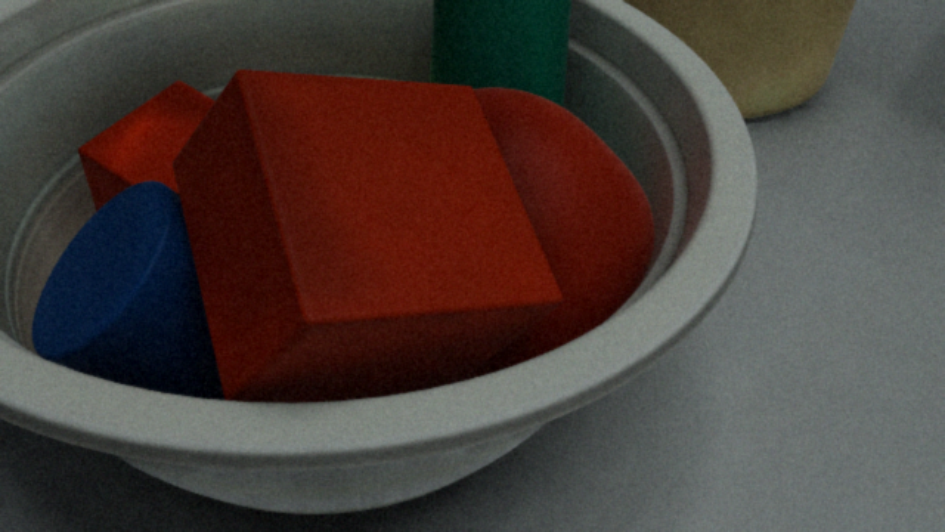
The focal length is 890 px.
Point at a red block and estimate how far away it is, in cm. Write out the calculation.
Location: (425, 240)
Endpoints: (193, 260), (515, 189)
Apparent size = sqrt((515 - 193)^2 + (260 - 189)^2) = 330 px
True size ≈ 4.5 cm
Depth = focal length * true size / apparent size = 890 * 4.5 / 330 = 12.1 cm
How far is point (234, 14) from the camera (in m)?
0.21
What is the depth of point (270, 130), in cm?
11.4
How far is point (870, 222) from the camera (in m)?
0.25
